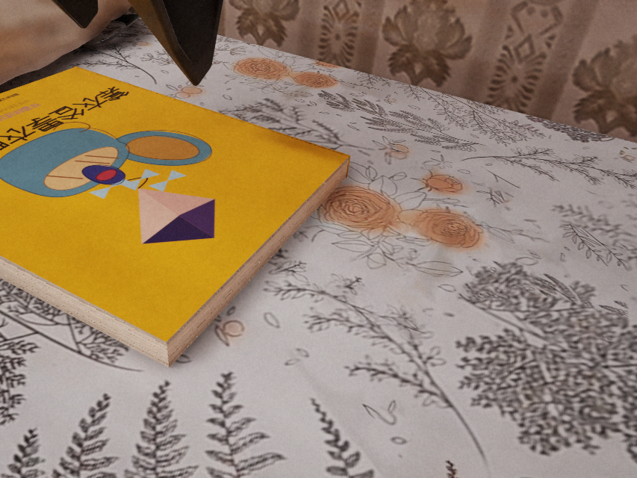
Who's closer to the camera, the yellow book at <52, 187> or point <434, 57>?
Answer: The yellow book at <52, 187>.
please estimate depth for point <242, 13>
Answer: 0.458 m.
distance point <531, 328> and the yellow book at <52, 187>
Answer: 0.199 m.
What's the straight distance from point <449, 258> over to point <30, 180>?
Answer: 0.181 m.
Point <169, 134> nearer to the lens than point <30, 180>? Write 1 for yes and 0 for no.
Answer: 0
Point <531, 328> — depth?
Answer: 0.202 m.
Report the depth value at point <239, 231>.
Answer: 0.208 m.
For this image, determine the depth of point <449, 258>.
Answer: 0.230 m.
